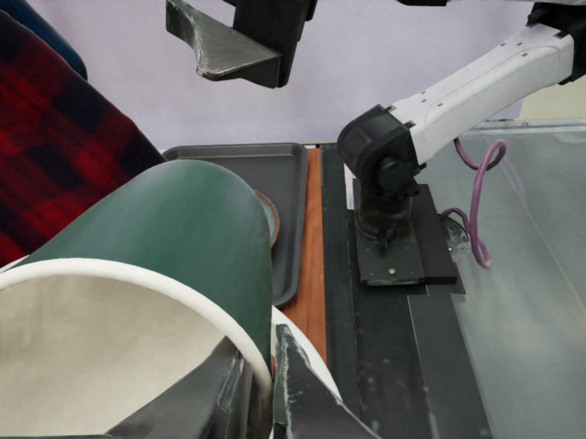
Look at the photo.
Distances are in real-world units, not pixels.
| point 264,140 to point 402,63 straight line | 283 mm. |
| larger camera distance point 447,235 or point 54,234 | Point 447,235. |
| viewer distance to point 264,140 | 853 mm. |
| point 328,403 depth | 88 mm. |
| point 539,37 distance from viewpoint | 475 mm. |
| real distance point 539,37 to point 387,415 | 416 mm. |
